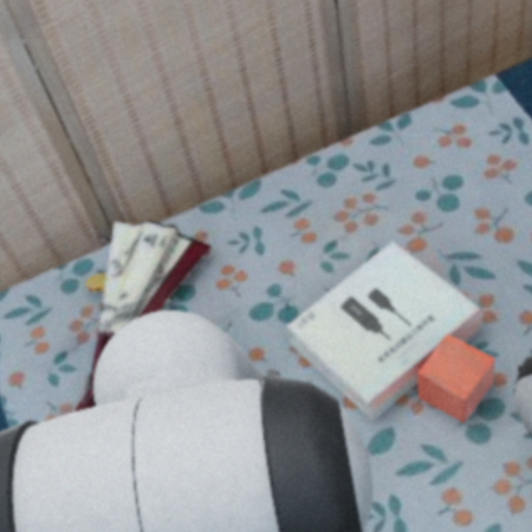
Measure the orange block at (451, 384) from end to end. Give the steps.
Real span ≈ 9.3 cm
Endpoints: (438, 409), (472, 347)
Span in pixels = √((472 − 438)² + (409 − 347)²) = 71 px
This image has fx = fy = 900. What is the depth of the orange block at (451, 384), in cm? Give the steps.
Distance = focal length × real span ÷ span in pixels = 900 × 9.3 ÷ 71 = 117.9 cm
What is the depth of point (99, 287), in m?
1.377
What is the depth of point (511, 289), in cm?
123.8
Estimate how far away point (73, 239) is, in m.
1.605
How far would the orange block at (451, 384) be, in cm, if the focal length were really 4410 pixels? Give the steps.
Distance = focal length × real span ÷ span in pixels = 4410 × 9.3 ÷ 71 = 577.6 cm
